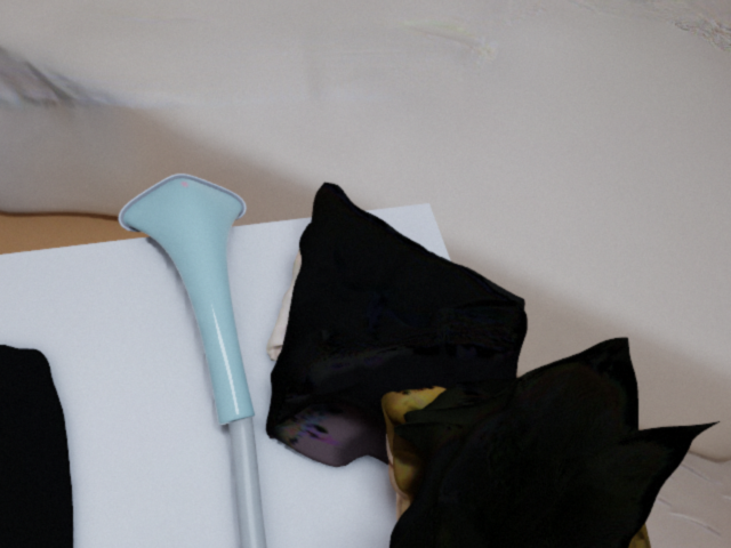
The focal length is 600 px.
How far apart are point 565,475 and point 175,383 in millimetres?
391

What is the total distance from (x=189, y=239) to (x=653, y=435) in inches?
18.82

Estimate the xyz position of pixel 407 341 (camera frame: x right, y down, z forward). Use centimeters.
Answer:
(4.2, 6.8, 60.8)

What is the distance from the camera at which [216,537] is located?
0.58 meters

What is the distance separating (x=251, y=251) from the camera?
722mm

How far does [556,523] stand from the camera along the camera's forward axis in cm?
46.9

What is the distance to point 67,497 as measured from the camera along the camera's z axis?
55.4cm

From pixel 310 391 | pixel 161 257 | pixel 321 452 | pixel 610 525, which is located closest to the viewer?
pixel 610 525

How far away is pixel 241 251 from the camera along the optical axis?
2.358 ft

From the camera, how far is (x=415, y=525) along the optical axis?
423 mm

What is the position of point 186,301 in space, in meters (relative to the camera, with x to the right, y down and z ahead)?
(-0.200, 0.031, 0.674)

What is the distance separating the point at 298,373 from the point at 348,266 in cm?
13.0

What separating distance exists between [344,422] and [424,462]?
133mm

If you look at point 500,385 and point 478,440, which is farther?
point 500,385

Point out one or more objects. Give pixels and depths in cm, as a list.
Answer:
- black folded garment (367, 316): 61.7 cm
- long hose (252, 514): 56.5 cm

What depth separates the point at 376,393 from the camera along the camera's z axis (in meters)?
0.59

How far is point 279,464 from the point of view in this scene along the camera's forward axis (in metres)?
0.62
